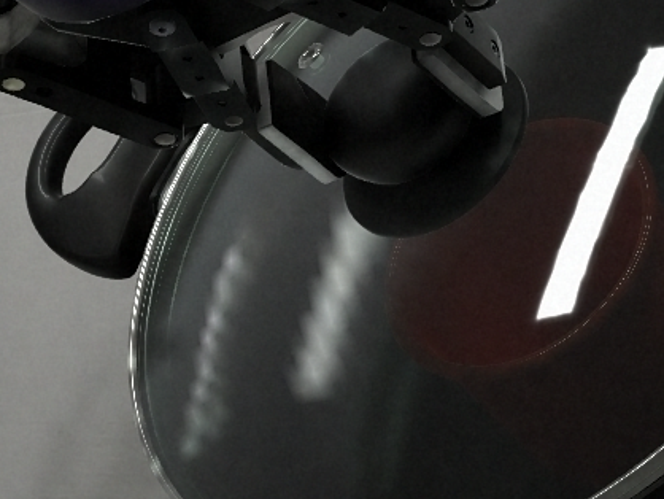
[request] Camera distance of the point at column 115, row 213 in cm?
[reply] 73.0
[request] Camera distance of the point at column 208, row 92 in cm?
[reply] 56.4
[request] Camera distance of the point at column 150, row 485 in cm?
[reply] 80.6
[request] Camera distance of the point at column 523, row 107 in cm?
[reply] 60.0
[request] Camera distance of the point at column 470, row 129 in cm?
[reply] 59.8
